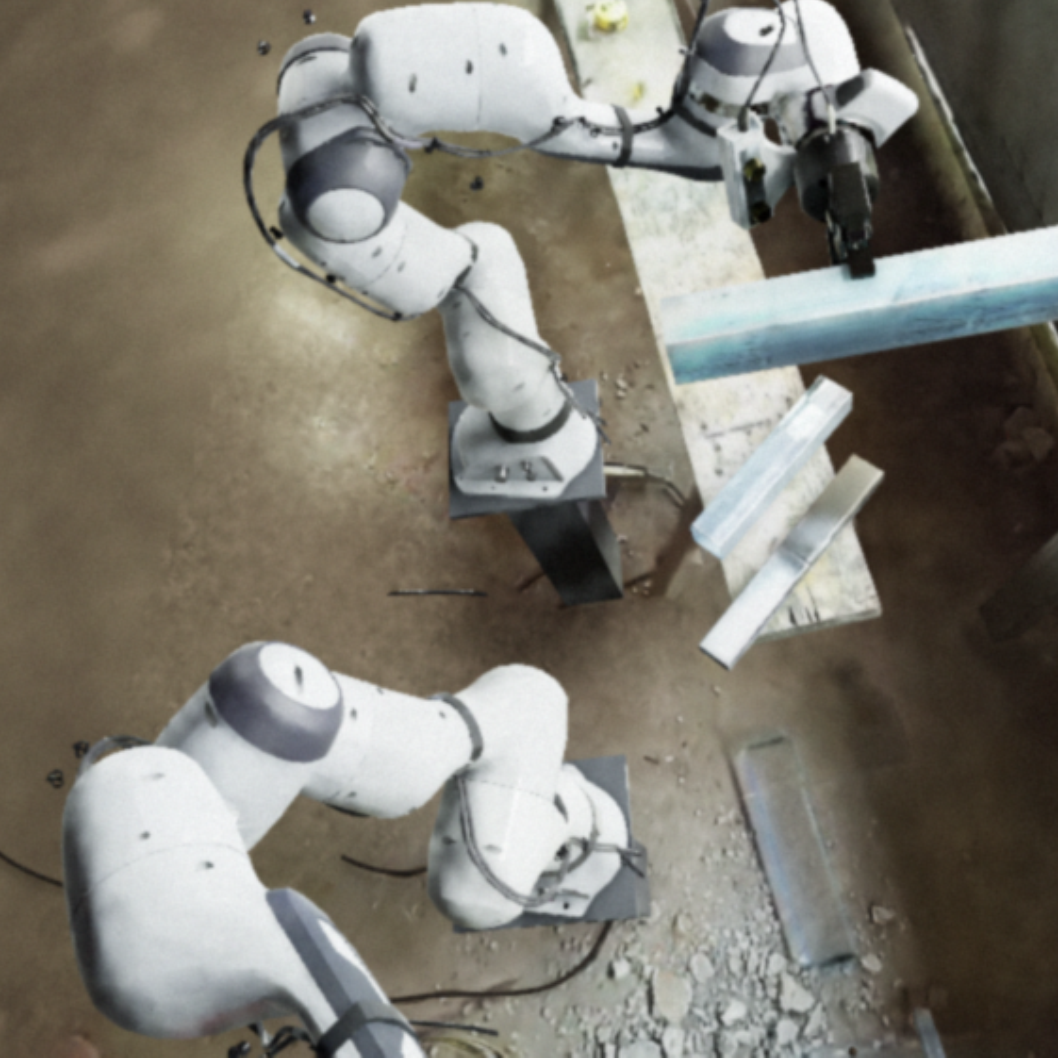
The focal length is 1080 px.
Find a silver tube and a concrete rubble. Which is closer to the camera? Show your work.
Silver tube: pixel (742, 636), depth ≈ 142.1 cm
Concrete rubble: pixel (677, 991), depth ≈ 176.1 cm
Compare the depths: 142.1 < 176.1
Answer: silver tube
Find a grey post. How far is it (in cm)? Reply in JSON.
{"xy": [1032, 591], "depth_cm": 172.1}
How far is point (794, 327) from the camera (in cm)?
94.7
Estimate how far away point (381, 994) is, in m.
0.614
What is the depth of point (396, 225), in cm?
113.3
